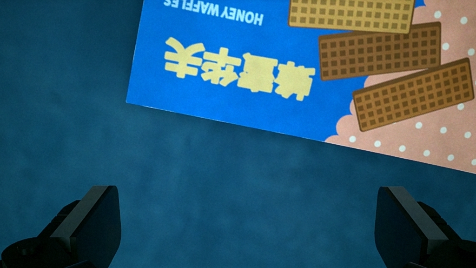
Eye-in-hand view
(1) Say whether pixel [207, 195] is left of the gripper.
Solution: yes
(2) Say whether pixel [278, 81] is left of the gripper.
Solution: no
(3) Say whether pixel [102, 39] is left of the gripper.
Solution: yes
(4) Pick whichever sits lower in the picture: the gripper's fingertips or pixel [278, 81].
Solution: the gripper's fingertips
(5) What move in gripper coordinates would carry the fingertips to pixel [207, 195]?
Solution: 0.025 m to the left; 0.051 m down; 0.123 m forward
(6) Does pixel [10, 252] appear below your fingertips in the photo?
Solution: yes
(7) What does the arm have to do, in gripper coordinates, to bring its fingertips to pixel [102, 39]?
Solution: 0.083 m to the left; 0.047 m up; 0.119 m forward
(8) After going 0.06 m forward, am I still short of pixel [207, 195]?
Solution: yes
